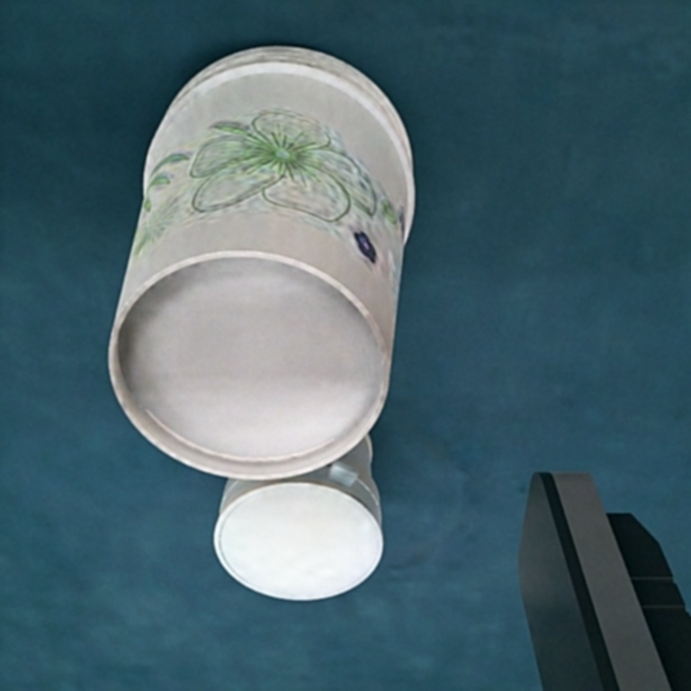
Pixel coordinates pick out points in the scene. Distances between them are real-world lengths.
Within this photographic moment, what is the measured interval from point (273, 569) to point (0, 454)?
4.50 inches

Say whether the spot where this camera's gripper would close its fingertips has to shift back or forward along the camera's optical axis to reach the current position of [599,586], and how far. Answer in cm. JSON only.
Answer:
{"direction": "back", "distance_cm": 2.9}

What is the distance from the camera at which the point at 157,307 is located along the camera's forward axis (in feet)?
0.479

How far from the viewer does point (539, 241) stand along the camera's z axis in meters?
0.247

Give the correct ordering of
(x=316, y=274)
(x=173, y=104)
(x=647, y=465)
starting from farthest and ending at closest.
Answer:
(x=647, y=465) > (x=173, y=104) > (x=316, y=274)

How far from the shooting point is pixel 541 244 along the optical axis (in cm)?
24.7

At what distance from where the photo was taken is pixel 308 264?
5.38 inches

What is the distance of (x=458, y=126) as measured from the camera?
0.743ft

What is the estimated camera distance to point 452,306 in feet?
0.851

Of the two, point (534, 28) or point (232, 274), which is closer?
point (232, 274)

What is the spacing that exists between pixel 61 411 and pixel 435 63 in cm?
17.3

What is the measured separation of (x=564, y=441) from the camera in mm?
291

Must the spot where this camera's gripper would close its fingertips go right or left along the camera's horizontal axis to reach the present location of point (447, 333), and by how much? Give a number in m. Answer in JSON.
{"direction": "right", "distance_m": 0.051}

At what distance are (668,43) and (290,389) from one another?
14.3 centimetres

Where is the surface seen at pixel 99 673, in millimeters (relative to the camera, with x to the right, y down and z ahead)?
(-113, 151, 369)

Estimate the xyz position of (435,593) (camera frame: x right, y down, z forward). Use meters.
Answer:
(0.038, 0.104, 0.338)

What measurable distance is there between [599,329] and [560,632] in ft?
0.604

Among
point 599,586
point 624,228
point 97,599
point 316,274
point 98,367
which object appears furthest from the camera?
point 97,599

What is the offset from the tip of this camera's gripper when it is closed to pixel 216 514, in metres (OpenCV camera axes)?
(-0.033, 0.045, 0.195)

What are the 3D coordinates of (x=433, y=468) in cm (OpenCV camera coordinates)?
(3.3, 4.6, 29.9)

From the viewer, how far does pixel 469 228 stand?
244 millimetres

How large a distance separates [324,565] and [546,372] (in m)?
0.099

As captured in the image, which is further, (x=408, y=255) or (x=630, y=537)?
(x=408, y=255)

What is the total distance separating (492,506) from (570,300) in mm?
93

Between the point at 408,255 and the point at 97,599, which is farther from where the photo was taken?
the point at 97,599

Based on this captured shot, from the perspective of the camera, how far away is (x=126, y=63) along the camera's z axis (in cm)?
21.7

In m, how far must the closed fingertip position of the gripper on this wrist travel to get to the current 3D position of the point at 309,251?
0.044
